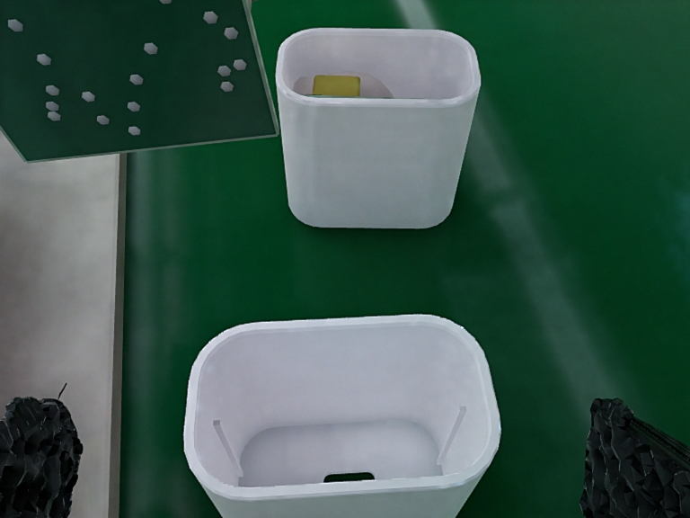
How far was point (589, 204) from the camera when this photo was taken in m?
0.166

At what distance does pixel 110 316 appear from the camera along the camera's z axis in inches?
5.41

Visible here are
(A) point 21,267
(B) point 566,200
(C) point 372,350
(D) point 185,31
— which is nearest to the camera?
(D) point 185,31

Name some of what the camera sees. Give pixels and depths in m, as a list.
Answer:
- white plastic case (408, 395): 0.116 m

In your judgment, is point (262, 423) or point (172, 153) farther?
point (172, 153)

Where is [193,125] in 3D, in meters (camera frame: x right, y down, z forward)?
(-0.019, -0.017, 0.077)

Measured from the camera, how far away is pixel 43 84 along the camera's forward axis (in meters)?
0.070

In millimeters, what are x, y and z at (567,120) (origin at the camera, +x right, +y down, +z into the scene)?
(69, -43, 186)

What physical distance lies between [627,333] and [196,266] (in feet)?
0.349

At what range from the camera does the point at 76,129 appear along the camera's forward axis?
0.250ft

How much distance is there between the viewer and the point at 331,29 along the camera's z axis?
140mm

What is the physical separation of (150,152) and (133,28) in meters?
0.117

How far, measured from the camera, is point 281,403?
11.6 centimetres

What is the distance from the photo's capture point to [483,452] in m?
0.082

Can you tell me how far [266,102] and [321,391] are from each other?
2.32 inches

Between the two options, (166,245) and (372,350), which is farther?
(166,245)

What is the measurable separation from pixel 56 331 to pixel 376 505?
8.8cm

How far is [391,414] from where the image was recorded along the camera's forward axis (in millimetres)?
124
